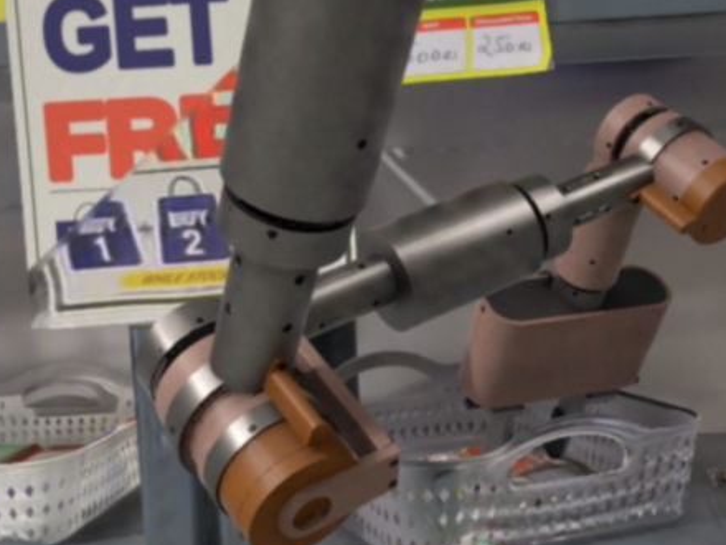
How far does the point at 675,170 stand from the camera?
2.405 feet

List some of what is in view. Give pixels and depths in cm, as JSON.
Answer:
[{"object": "white basket", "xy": [101, 484], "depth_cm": 99.2}]

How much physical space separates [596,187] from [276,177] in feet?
0.948

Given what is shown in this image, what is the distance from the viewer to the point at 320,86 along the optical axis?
18.52 inches

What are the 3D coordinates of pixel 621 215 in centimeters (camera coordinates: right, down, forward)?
(16.8, -3.7, 80.0)

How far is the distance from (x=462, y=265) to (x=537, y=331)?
0.190 metres

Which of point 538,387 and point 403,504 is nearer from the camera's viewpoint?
point 403,504

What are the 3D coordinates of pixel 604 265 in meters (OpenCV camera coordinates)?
(0.162, -0.005, 0.826)

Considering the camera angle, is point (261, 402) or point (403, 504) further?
point (403, 504)

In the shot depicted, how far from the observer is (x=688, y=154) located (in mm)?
733

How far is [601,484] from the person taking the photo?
0.861 meters

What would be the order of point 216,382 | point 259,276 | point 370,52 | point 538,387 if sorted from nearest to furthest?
point 370,52 < point 259,276 < point 216,382 < point 538,387

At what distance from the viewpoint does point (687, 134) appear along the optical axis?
29.29 inches

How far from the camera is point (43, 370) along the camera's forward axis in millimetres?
1246

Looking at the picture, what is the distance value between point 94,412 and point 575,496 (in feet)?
1.850

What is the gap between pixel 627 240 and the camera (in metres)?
0.820

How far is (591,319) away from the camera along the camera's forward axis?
85.3 cm

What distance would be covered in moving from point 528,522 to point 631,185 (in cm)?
25.1
